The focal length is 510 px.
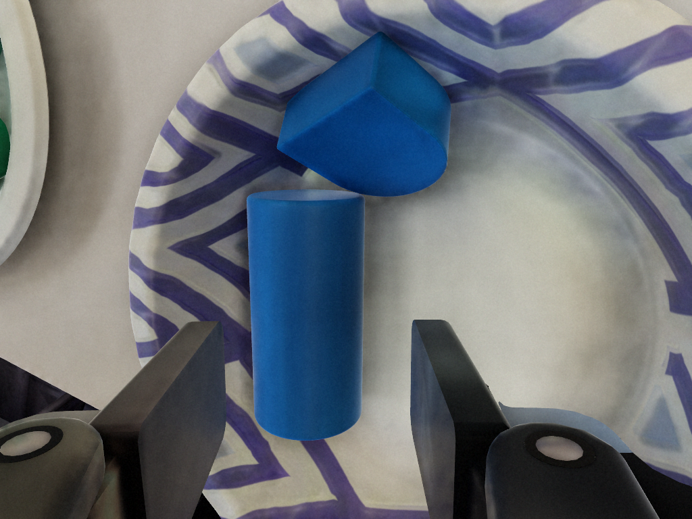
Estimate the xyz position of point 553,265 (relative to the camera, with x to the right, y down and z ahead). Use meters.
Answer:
(0.048, 0.001, 0.119)

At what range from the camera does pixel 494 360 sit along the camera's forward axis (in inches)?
5.12

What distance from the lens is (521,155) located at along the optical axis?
11.6 centimetres

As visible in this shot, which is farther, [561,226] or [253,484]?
[253,484]

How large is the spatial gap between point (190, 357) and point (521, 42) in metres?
0.07

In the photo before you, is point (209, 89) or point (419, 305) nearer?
point (209, 89)

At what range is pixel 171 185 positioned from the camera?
0.408 feet

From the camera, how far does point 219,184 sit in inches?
5.17

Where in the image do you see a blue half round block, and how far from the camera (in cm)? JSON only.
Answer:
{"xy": [354, 117], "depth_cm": 10.0}

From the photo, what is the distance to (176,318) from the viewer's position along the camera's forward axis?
5.46 inches

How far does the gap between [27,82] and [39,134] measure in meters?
0.01

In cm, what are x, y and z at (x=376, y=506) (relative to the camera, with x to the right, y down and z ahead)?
(0.8, 6.7, 14.0)

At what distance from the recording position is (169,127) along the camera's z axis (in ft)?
0.39

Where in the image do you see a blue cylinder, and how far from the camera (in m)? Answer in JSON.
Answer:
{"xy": [328, 311], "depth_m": 0.121}

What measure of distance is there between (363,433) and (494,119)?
0.10 meters

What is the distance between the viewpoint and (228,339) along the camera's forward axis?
14.8 cm

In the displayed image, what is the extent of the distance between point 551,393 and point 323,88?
9.0cm

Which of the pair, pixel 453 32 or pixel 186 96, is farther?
pixel 186 96

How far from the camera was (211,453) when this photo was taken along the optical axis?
82 mm
